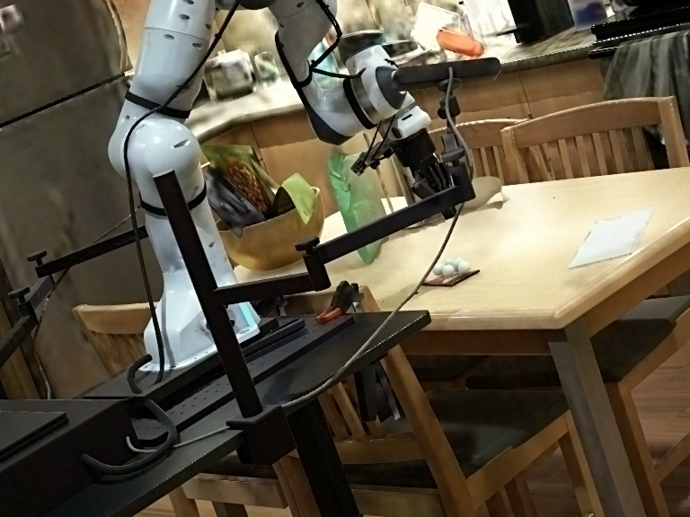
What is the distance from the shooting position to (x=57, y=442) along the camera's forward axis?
2395 mm

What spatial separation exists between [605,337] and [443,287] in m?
0.602

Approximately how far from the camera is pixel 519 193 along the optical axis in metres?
3.686

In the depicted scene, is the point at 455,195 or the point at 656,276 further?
the point at 656,276

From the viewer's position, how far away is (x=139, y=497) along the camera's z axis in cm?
230.4

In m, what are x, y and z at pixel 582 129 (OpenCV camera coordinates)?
(0.546, -0.296, 3.809)

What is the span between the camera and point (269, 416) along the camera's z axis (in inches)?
95.52

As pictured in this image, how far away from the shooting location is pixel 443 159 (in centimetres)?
236.6

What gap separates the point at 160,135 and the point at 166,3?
0.231 m

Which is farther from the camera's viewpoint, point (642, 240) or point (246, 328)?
point (642, 240)

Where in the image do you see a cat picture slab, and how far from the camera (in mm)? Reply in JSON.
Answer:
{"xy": [448, 280], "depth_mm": 3156}

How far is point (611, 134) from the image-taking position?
4968mm

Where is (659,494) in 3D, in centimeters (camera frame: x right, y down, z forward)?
(66.4, 49.7, 349.3)

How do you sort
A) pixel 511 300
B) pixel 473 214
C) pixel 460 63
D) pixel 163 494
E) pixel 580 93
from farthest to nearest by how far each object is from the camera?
pixel 580 93 → pixel 473 214 → pixel 511 300 → pixel 460 63 → pixel 163 494

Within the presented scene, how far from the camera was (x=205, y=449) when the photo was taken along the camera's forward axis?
2.408m

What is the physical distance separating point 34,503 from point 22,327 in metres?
0.687

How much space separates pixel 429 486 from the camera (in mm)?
3156

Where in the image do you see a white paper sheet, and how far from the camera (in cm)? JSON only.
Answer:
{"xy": [627, 230], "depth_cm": 309.7}

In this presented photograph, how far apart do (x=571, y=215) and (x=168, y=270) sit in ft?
3.195
